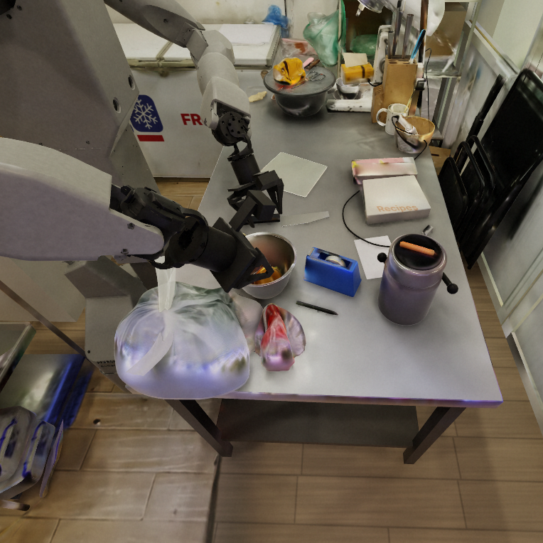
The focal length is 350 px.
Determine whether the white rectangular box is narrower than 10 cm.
no
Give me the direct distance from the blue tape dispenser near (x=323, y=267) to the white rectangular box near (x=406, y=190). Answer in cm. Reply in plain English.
Around 44.4 cm.
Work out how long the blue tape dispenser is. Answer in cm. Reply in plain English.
15.7 cm, roughly.
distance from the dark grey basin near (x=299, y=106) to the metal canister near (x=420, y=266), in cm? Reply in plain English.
The distance is about 105.8 cm.
